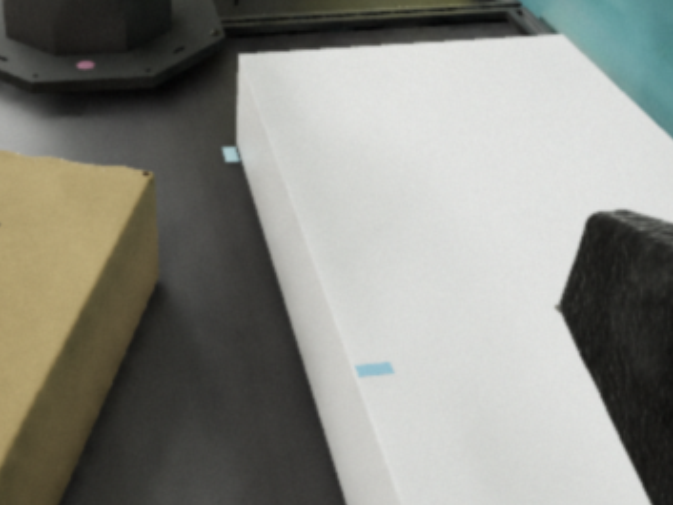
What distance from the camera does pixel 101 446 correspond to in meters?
0.391

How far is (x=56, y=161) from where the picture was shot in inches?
17.27

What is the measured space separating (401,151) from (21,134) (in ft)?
0.878

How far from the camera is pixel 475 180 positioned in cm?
46.1

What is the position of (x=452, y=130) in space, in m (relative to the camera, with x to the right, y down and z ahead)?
(0.061, -0.066, 0.498)

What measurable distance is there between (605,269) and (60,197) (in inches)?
14.42

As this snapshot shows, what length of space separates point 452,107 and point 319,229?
0.142 metres

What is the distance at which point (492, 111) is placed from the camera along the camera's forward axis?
1.697 ft

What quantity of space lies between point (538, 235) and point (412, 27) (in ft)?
1.237

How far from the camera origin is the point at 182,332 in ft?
1.481

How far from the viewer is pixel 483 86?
1.771 feet

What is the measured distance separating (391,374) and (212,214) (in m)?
0.214

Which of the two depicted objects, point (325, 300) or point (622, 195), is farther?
point (622, 195)

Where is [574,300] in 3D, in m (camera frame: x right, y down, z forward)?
(0.022, 0.004, 0.088)

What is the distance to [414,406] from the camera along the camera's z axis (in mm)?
340

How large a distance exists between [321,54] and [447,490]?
32.2 cm

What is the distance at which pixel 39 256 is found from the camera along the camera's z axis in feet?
1.243

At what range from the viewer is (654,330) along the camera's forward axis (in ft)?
0.247

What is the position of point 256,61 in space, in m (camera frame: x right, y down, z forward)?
(-0.049, -0.117, 0.546)

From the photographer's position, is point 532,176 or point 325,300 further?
point 532,176
